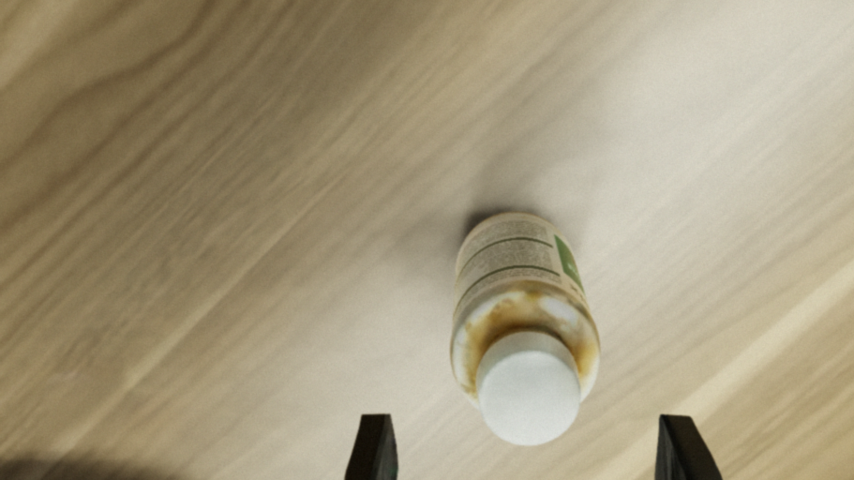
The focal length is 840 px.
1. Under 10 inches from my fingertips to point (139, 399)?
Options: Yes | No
Yes
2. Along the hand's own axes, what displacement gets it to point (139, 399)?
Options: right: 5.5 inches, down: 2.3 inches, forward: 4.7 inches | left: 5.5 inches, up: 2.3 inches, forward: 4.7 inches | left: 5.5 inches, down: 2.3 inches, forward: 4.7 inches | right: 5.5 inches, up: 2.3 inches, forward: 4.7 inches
left: 5.5 inches, down: 2.3 inches, forward: 4.7 inches
